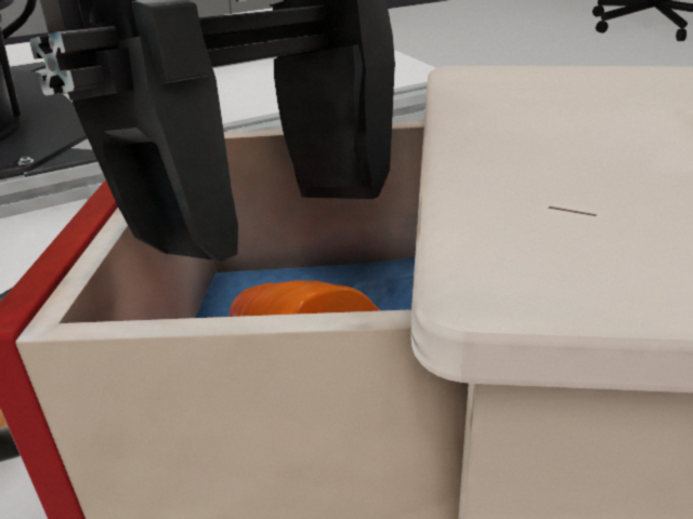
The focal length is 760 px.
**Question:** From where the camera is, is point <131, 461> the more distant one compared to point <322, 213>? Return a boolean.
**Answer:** false

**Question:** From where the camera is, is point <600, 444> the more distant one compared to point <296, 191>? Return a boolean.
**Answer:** false

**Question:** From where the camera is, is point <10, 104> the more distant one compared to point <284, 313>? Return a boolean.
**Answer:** true

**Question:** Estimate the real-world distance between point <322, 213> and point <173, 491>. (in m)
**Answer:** approx. 0.110 metres

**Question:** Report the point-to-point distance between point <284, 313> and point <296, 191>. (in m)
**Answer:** approx. 0.073 metres

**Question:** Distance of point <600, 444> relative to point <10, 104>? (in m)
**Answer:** approx. 0.423 metres

